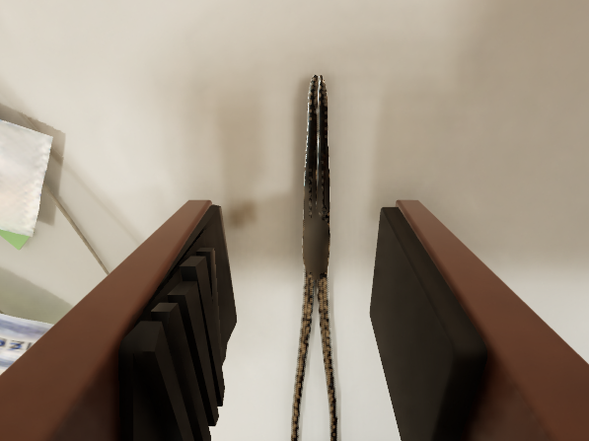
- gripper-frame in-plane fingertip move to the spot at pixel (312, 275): 0.2 centimetres right; 1.4 centimetres down.
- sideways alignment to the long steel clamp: 0.3 centimetres right.
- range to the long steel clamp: 7.6 centimetres.
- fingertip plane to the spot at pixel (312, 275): 1.7 centimetres.
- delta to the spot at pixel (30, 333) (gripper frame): 7.5 centimetres left; 3.0 centimetres down; 1.3 centimetres forward.
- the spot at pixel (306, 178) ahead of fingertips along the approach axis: 1.8 centimetres.
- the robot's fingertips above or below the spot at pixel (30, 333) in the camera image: Above.
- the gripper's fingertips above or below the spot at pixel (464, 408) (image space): Above.
